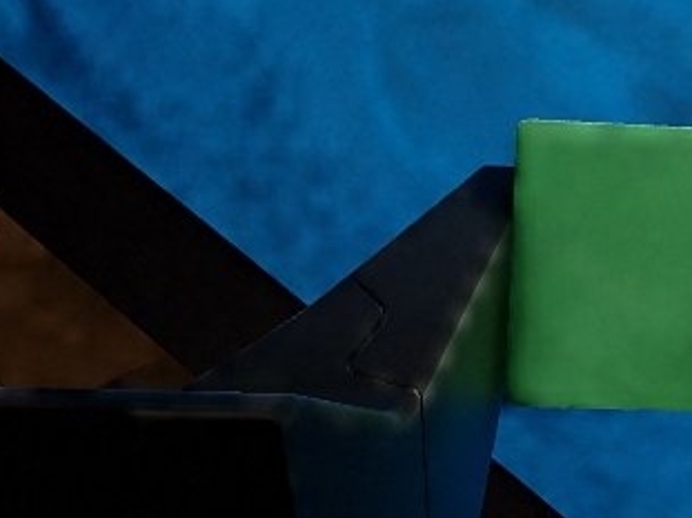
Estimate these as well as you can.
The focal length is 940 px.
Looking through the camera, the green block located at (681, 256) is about 3.4 inches away.
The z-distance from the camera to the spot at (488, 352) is 3.4 inches.
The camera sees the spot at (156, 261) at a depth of 12.5 inches.
